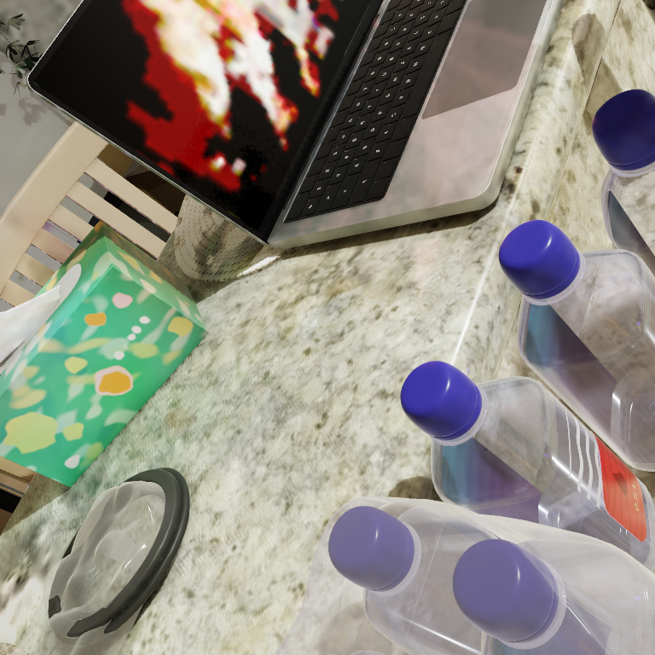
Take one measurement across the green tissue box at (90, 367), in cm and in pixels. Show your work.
Real span ≈ 13.3 cm
Endpoints: (20, 304), (139, 410)
Span in the image = √((139 - 20)² + (410 - 304)²) = 159 px
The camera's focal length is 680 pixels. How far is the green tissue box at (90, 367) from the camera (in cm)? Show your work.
Distance = focal length × real span / span in the image = 680 × 13.3 / 159 = 56.9 cm
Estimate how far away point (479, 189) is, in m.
0.415
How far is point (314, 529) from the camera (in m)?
0.378
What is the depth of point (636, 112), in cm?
29.2
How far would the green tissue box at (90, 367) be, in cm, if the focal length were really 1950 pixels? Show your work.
Distance = focal length × real span / span in the image = 1950 × 13.3 / 159 = 163.1 cm
